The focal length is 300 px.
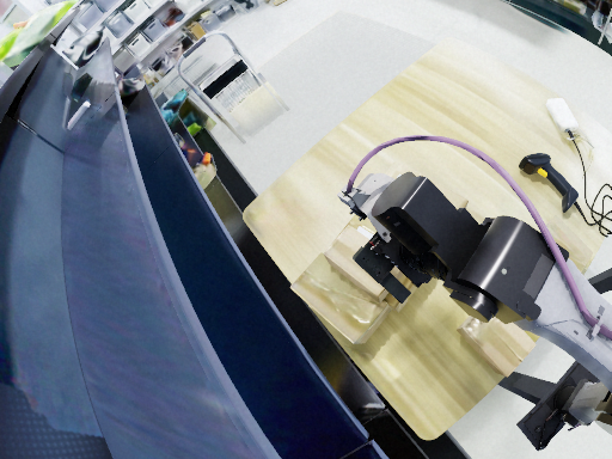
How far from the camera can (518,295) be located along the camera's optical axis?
17.9cm

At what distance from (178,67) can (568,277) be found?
1.899 meters

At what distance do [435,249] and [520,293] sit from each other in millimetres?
82

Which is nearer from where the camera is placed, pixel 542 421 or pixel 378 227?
pixel 378 227

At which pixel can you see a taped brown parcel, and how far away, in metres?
(352, 314), 0.551 metres

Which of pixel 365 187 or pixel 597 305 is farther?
pixel 365 187

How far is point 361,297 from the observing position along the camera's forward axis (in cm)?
56.2

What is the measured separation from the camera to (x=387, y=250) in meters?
0.362

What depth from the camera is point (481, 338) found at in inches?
18.38

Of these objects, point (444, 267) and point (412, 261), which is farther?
point (412, 261)

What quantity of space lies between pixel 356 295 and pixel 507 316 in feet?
1.242

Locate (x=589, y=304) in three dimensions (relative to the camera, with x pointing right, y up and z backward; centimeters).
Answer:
(21.6, -5.7, -15.0)

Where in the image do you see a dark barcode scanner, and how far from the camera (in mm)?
[540,160], 560 mm

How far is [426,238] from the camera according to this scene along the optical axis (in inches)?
9.86

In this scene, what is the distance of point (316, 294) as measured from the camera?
58.9cm

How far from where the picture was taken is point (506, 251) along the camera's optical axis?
19.4 cm

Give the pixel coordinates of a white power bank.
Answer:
[561,110]

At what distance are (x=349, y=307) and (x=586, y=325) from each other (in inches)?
17.26

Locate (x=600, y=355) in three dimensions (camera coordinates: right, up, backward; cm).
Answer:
(22.4, -9.6, -13.4)

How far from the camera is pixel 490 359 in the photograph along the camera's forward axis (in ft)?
1.466
